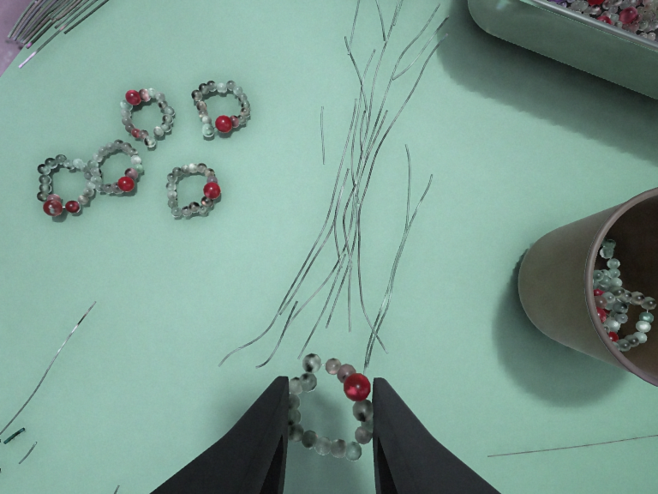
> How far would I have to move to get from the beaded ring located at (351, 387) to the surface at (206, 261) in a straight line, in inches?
4.4 inches
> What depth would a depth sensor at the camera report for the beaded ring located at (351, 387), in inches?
4.3 inches
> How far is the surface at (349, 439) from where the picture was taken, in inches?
7.5 inches
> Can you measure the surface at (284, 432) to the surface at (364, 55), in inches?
6.9 inches
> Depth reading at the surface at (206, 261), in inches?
7.7 inches
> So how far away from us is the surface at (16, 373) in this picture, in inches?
7.6 inches
